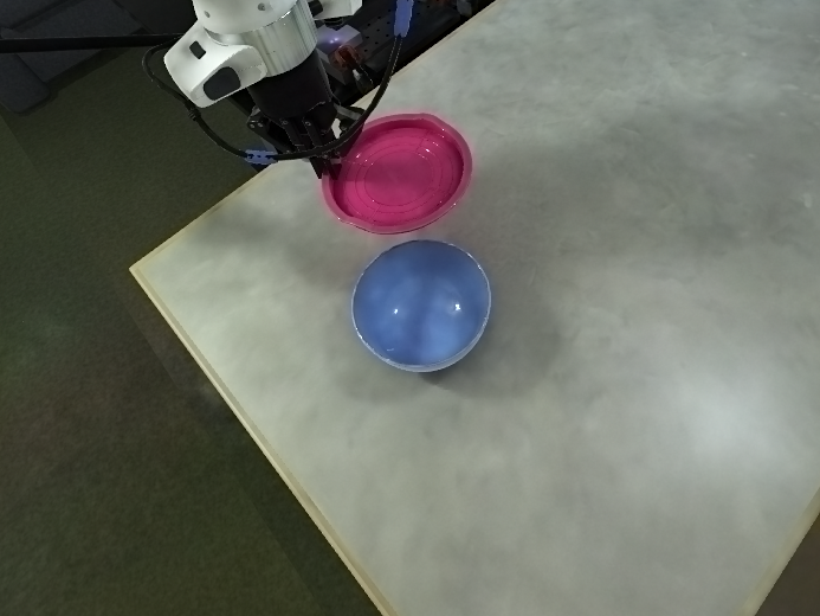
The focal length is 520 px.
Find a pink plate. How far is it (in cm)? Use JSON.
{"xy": [394, 165], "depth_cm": 62.7}
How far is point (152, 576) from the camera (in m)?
1.19
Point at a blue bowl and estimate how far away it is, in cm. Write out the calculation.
Position in the image: (391, 300)
Endpoints: (361, 274), (481, 334)
Size in the image = sqrt((481 - 361)**2 + (334 - 274)**2) = 134 px
Physical size ~ 14.8 cm
Depth = focal length * physical size / size in the image = 520 * 14.8 / 134 = 57.4 cm
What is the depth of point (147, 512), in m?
1.27
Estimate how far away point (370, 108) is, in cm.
47.2
